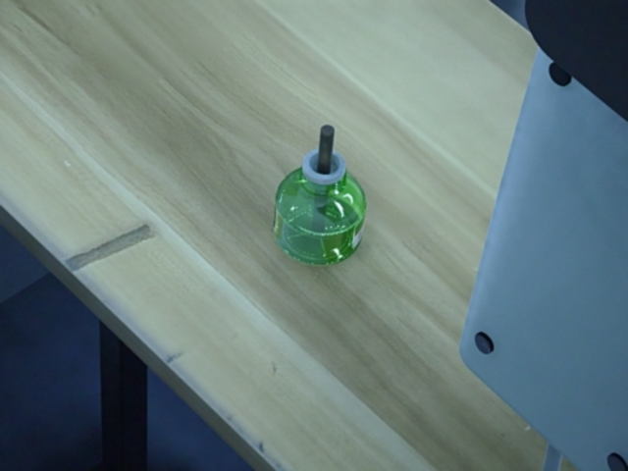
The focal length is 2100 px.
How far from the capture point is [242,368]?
1005 mm

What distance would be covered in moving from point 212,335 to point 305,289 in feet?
0.179

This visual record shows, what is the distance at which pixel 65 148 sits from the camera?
109.1 centimetres

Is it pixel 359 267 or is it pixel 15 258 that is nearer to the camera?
pixel 359 267

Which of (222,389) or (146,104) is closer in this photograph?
(222,389)

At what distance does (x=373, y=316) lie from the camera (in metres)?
1.031

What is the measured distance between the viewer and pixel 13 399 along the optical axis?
5.979 ft

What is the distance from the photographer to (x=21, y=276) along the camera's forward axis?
1.887 m

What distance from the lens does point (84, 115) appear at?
3.631ft

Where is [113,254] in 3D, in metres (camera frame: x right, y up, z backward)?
(-0.100, -0.010, -1.046)

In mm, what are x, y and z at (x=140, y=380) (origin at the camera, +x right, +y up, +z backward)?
(-127, -106, -1537)

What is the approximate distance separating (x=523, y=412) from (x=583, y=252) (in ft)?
0.309

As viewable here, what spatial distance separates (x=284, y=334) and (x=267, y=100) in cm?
15.8

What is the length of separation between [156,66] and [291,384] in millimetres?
223

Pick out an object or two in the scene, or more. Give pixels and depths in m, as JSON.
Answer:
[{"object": "green liquid bottle", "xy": [332, 220], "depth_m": 1.027}]

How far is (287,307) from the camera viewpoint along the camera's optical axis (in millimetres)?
1031

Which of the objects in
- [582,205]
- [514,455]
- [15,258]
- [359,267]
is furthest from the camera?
[15,258]

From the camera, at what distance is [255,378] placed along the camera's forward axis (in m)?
1.002
